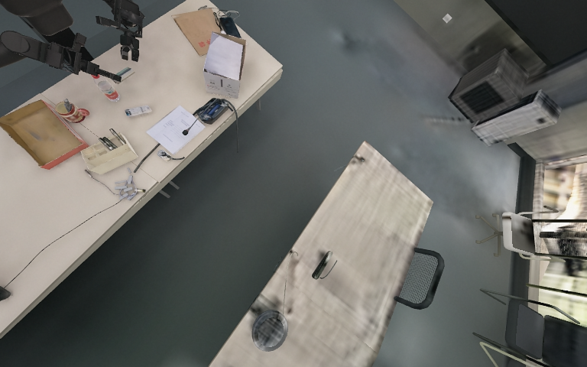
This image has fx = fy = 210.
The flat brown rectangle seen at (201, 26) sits 5.4 feet from the camera.
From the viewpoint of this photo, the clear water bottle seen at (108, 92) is 4.2 feet away.
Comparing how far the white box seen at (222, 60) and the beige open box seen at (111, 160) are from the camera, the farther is the white box.
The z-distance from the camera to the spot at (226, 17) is 5.5 feet.
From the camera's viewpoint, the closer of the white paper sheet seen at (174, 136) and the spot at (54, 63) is the spot at (54, 63).
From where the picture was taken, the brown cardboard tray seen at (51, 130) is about 4.1 feet away.
